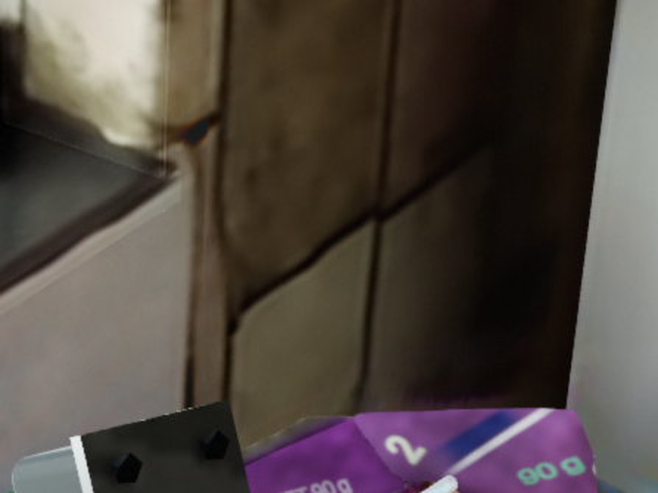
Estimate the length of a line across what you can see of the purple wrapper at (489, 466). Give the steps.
Physical span ≈ 5.9 cm
Endpoints: (388, 468), (594, 464)
Span in pixels = √((594 - 388)² + (468 - 464)²) = 206 px
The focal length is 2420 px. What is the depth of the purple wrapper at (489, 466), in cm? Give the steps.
Distance = focal length × physical span / span in pixels = 2420 × 5.9 / 206 = 69.3 cm
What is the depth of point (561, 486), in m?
0.659
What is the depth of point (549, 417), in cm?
66.0
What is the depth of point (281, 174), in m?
0.725
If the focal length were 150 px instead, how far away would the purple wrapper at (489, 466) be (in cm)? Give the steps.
Distance = focal length × physical span / span in pixels = 150 × 5.9 / 206 = 4.3 cm
